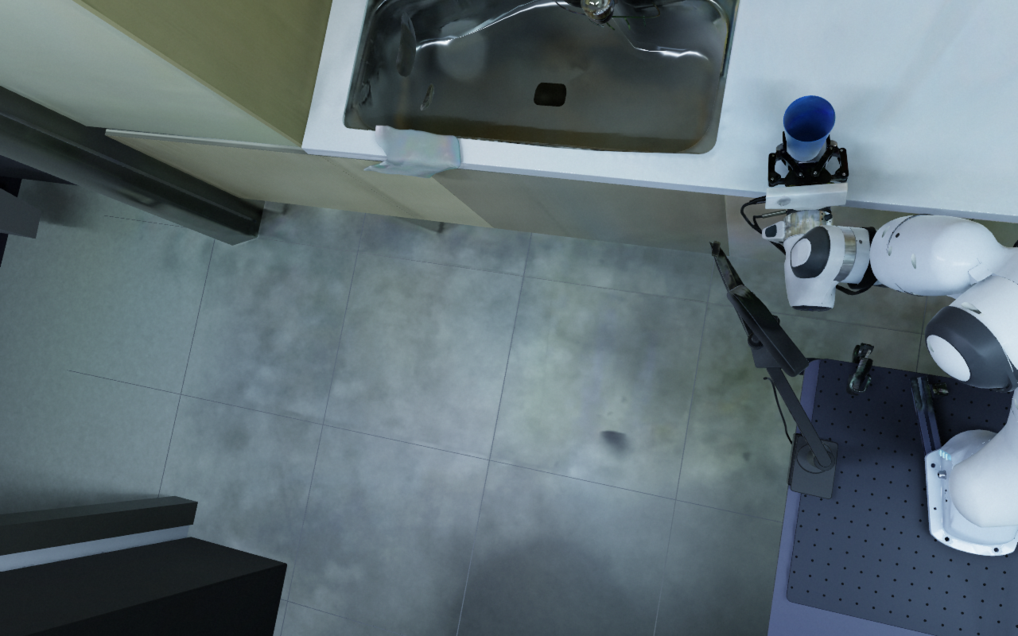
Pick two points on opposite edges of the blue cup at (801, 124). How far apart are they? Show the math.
True size ≈ 8.6 cm
Edges: (784, 114), (826, 138)
Size in pixels = sqrt((826 - 784)^2 + (138 - 114)^2) = 48 px
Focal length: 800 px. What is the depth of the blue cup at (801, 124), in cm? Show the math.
Distance from the camera = focal length * true size / size in pixels = 800 * 8.6 / 48 = 143.3 cm
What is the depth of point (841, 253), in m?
1.307
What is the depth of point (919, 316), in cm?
223.9
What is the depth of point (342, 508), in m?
2.653
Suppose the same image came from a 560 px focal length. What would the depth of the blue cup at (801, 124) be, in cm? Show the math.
Distance from the camera = focal length * true size / size in pixels = 560 * 8.6 / 48 = 100.3 cm
